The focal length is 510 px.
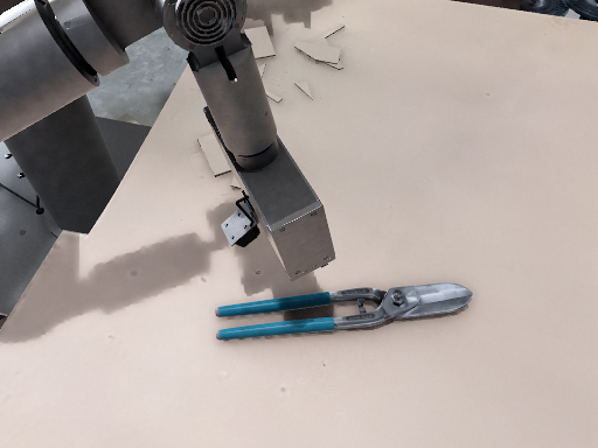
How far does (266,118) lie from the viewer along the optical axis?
1.199 feet

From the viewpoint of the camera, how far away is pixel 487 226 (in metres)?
0.629

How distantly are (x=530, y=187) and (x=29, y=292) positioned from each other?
0.625 metres

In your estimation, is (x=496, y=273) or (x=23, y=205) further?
(x=23, y=205)

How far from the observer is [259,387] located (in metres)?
0.511

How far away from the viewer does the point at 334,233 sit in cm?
62.0

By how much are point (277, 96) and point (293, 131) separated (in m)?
0.071

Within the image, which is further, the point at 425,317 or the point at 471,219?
the point at 471,219

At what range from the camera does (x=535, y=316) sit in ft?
1.841

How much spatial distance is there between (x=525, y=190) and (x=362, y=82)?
0.284m

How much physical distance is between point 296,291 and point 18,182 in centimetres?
86.2

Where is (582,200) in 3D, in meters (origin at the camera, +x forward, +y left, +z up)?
(0.653, -0.364, 0.031)

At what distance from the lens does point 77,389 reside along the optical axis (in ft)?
1.666

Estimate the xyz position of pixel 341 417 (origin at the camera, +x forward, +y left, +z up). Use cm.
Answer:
(49.6, -4.2, -18.9)

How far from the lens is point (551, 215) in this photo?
2.099 feet

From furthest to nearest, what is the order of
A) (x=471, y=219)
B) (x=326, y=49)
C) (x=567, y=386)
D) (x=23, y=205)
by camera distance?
1. (x=23, y=205)
2. (x=326, y=49)
3. (x=471, y=219)
4. (x=567, y=386)

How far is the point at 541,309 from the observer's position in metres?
0.566
